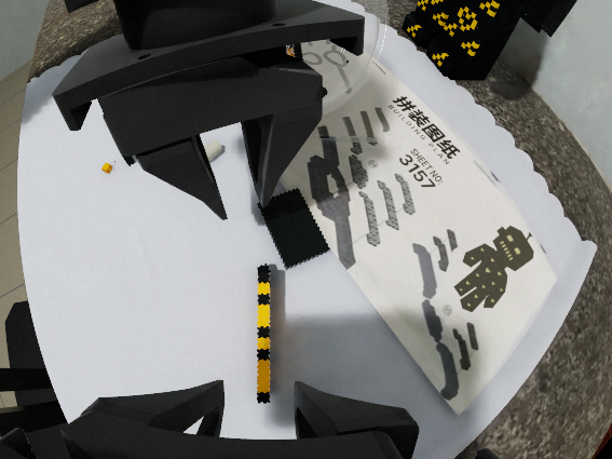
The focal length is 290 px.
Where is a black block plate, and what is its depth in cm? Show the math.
Position in the image: (284, 214)
Edges: (279, 195), (308, 261)
Apparent span = sqrt((308 - 279)**2 + (261 - 195)**2) = 72 px
Physical span ~ 5.1 cm
Depth = focal length * physical span / apparent span = 290 * 5.1 / 72 = 20.5 cm
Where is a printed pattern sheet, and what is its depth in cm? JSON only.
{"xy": [390, 169], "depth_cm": 22.2}
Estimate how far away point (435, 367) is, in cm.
14.7
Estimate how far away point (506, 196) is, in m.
0.21
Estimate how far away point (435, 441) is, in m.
0.12
